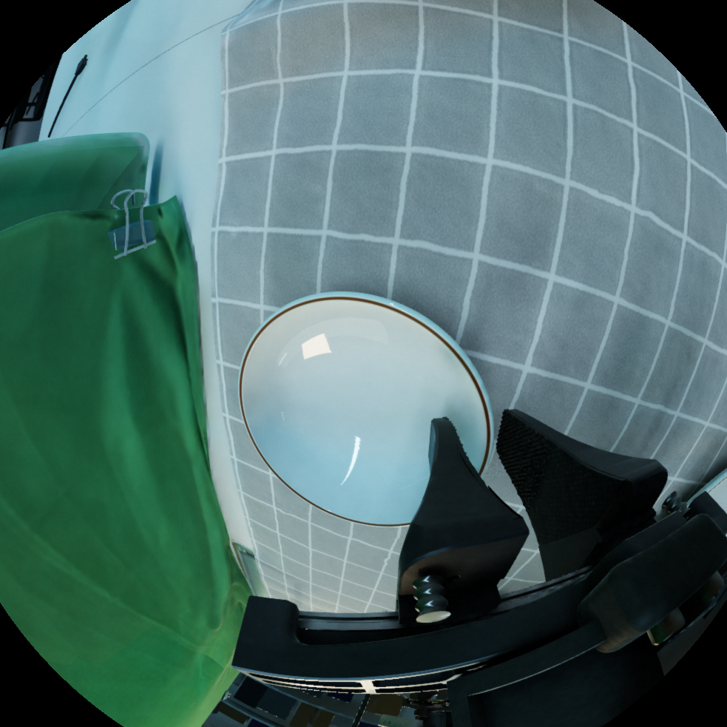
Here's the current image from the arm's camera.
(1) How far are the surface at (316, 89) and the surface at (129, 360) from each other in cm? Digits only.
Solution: 20.7
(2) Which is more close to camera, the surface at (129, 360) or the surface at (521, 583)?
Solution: surface at (129, 360)
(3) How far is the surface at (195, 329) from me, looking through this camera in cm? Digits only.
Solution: 19.9
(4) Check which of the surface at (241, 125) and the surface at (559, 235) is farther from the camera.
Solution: surface at (241, 125)
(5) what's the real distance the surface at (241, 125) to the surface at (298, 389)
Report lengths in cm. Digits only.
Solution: 16.9
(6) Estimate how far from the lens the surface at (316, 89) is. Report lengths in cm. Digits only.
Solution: 11.3
